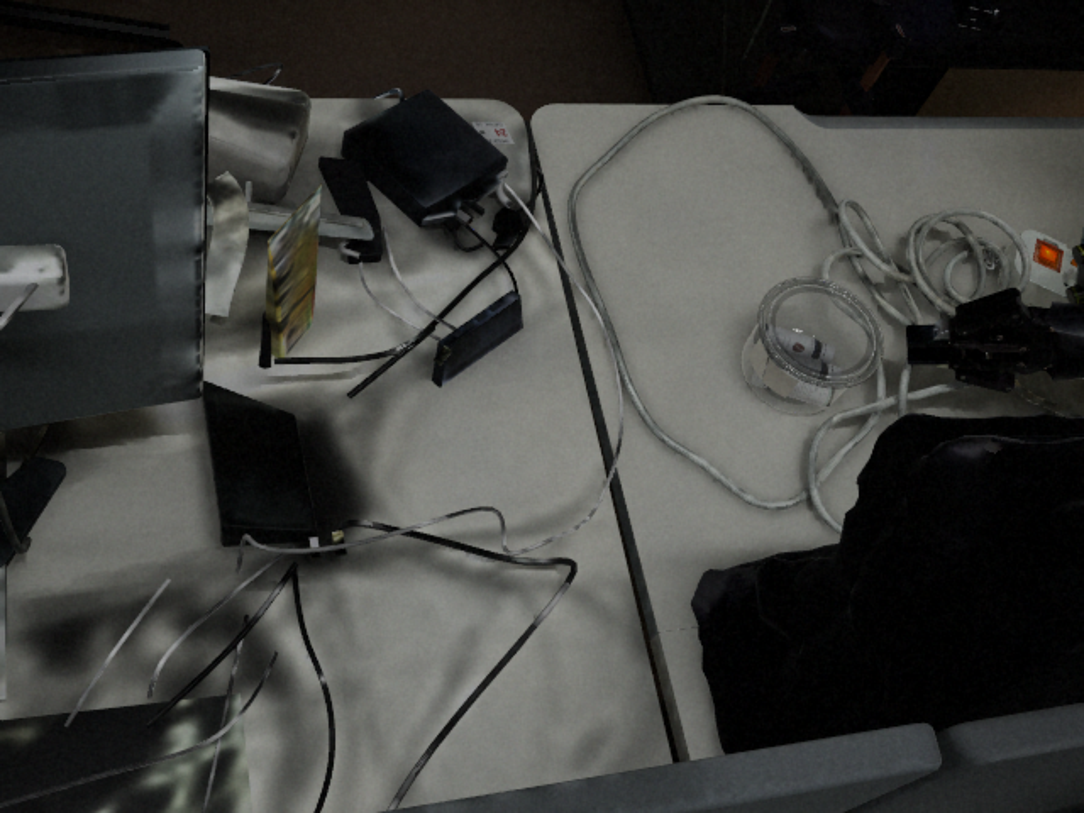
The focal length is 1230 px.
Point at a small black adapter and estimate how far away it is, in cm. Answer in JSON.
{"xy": [466, 339], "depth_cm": 111.5}
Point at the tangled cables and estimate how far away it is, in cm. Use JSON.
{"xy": [915, 270], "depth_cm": 129.7}
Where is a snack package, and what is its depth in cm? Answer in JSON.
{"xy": [295, 249], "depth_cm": 101.3}
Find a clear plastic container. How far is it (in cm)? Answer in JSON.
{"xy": [764, 365], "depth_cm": 117.4}
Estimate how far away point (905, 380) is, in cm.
118.4
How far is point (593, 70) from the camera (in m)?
2.394
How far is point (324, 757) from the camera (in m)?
0.951
